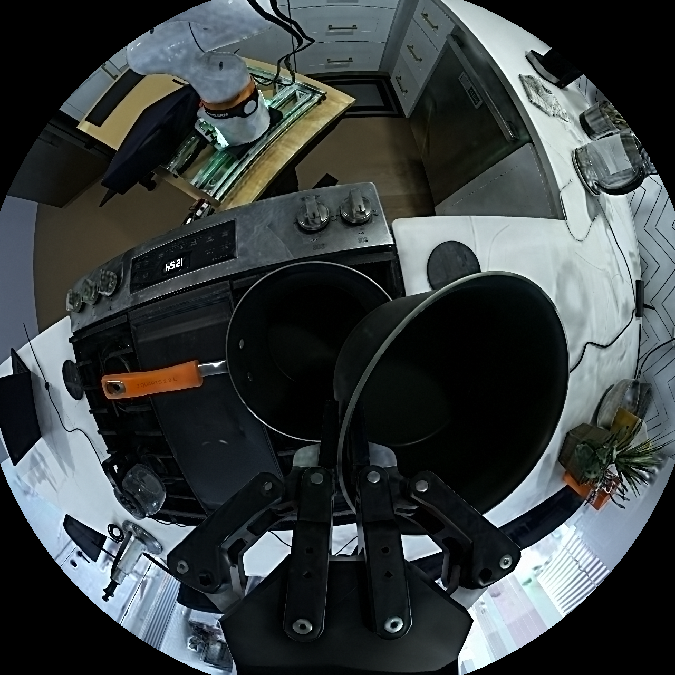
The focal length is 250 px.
farther target (the spot at (x=301, y=472), the glass coffee carafe at (x=147, y=498)): glass coffee carafe at (x=147, y=498)
the cast iron grate at (x=391, y=256) camera range (centimeters): 35.8
real distance the spot at (x=422, y=196) to the dark pot at (x=305, y=338) (centimeters): 129.6
